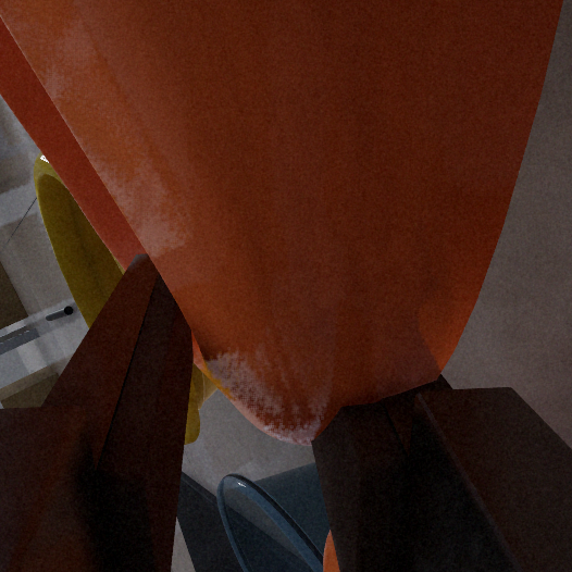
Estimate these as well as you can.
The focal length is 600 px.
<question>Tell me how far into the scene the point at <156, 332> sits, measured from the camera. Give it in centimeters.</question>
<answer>5.8 centimeters.</answer>
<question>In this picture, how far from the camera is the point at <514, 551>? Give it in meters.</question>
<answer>0.025 meters.</answer>
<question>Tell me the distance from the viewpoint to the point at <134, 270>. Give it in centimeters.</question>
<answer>7.4 centimeters.</answer>
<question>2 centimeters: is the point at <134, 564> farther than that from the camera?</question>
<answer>Yes.</answer>
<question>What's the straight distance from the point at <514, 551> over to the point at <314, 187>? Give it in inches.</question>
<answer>0.7 inches.</answer>
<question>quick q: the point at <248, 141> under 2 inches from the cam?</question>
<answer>Yes.</answer>
